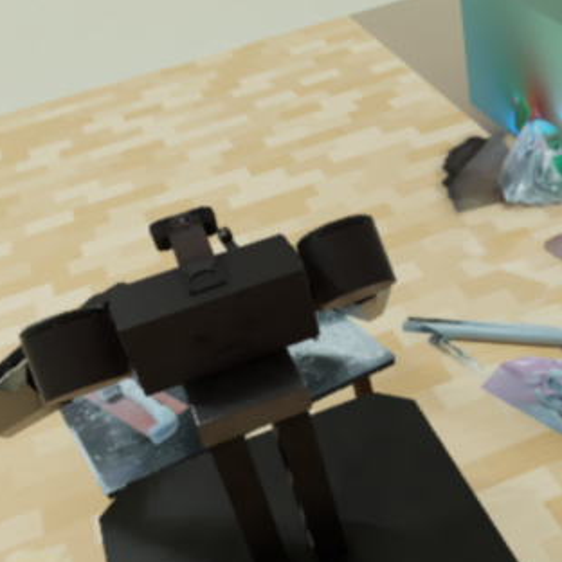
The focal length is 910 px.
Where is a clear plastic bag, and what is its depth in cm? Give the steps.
Location: (546, 172)
Edges: (536, 117), (536, 204)
Size in pixels = 204 - 117 = 87 px
Real size ≈ 24.3 cm
Depth = focal length * real size / size in pixels = 910 * 24.3 / 87 = 254.2 cm
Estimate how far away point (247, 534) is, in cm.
135.4
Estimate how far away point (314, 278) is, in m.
1.286
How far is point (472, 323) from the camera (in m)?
2.231
